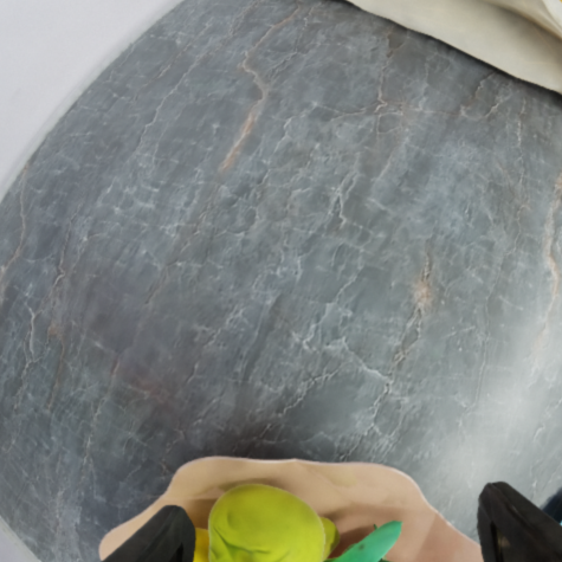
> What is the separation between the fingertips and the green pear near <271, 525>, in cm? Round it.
8 cm
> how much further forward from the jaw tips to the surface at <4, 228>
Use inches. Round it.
8 in
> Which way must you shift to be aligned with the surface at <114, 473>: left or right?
left
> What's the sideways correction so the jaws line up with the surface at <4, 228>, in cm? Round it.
left 30 cm
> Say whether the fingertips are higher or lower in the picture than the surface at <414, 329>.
lower
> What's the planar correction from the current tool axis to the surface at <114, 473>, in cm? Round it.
left 16 cm; down 12 cm
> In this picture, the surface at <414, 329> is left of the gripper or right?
right
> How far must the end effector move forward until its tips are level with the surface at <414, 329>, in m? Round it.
0.16 m
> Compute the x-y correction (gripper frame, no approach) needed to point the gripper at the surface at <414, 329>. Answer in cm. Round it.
right 6 cm; down 1 cm
